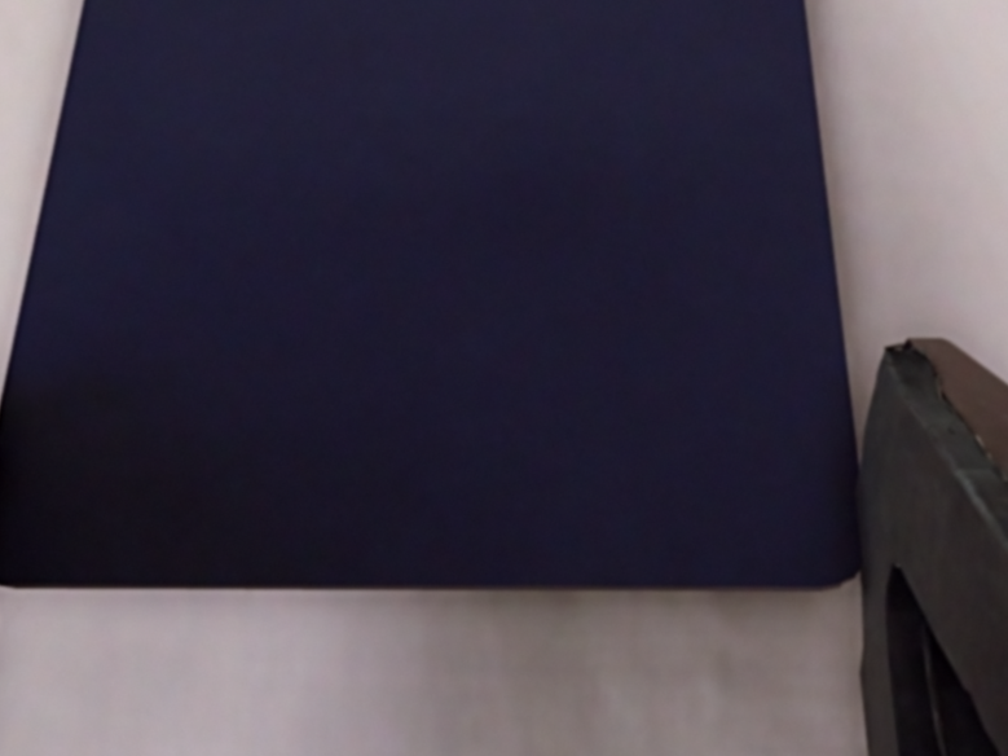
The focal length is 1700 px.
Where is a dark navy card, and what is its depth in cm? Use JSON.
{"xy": [418, 127], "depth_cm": 12.0}
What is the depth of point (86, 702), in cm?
13.8
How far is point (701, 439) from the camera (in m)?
0.106
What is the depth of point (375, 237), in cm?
11.5
